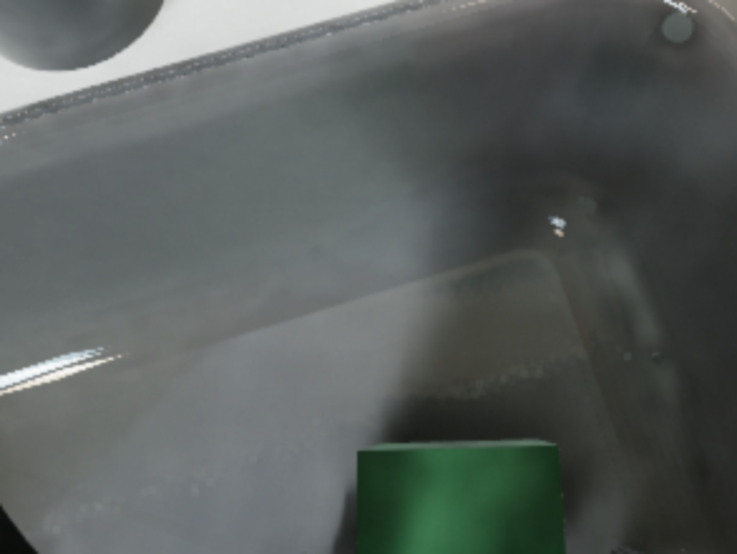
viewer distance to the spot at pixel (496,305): 174 mm
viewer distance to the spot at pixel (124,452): 179 mm
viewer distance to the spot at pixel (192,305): 180 mm
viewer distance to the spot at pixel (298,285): 179 mm
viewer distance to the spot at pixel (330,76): 125 mm
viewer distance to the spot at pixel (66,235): 150 mm
